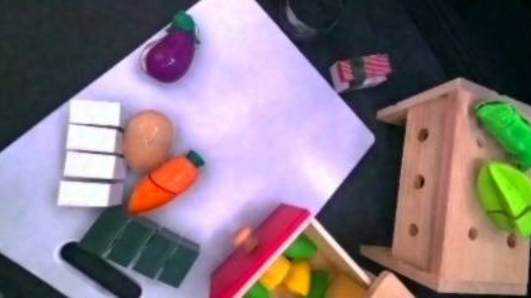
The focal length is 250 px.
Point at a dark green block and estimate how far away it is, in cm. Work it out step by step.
Location: (155, 263)
Opposite edges: (146, 246), (167, 260)
Apparent span = sqrt((167 - 146)**2 + (260 - 246)**2) = 25 px
Physical span ~ 2.3 cm
Distance = focal length * physical span / apparent span = 250 * 2.3 / 25 = 23.0 cm
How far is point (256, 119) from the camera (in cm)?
30.4
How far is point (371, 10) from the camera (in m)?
0.378
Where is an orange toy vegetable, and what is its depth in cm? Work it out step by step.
Location: (182, 177)
Opposite edges: (163, 187), (197, 154)
Apparent span = sqrt((197 - 163)**2 + (187 - 154)**2) = 47 px
Physical span ~ 4.5 cm
Distance = focal length * physical span / apparent span = 250 * 4.5 / 47 = 23.9 cm
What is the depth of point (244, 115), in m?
0.300
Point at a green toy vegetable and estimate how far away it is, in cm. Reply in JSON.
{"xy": [506, 129], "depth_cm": 23.6}
